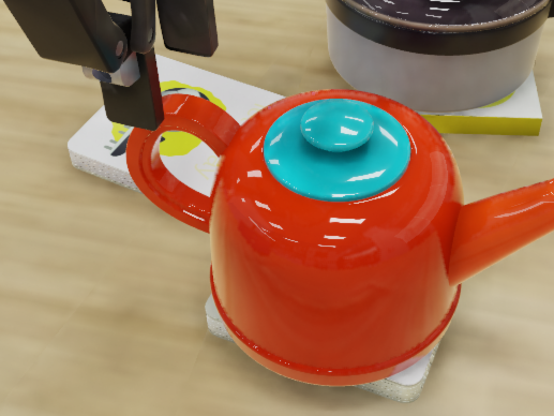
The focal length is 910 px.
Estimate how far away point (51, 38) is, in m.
0.279
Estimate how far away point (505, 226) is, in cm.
32.9
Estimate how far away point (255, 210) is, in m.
0.332
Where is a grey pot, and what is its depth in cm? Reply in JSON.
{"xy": [420, 85], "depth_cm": 47.4}
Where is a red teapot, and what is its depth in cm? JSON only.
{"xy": [315, 278], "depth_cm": 32.5}
